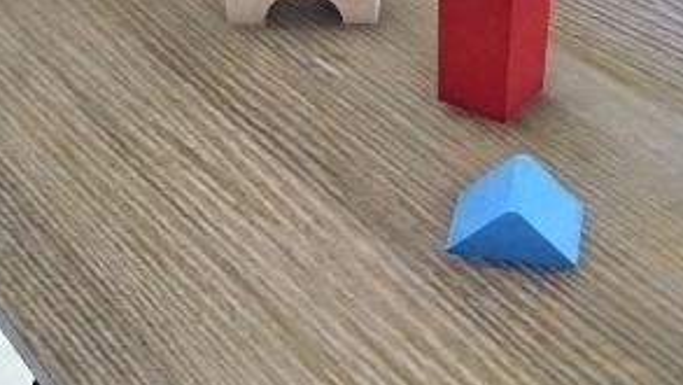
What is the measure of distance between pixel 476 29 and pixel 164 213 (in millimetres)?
122

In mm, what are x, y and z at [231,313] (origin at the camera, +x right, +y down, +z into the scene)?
(-32, 36, 325)

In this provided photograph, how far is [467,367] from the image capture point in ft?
0.99

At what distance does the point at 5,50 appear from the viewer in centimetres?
45.3

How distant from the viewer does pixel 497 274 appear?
33.2 centimetres

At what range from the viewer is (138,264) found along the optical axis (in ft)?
1.13

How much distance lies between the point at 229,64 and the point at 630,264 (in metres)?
0.18

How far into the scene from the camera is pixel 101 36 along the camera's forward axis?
0.46 m

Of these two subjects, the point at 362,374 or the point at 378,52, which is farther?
the point at 378,52

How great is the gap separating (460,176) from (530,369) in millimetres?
89

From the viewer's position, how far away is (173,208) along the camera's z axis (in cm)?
36.5

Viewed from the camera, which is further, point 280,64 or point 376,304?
point 280,64

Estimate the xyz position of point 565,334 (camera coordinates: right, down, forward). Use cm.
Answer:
(6.3, 4.0, 31.1)

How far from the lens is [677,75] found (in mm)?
413

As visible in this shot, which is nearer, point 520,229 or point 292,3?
point 520,229

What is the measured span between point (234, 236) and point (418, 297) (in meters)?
0.07

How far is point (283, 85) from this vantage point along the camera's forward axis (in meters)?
0.42
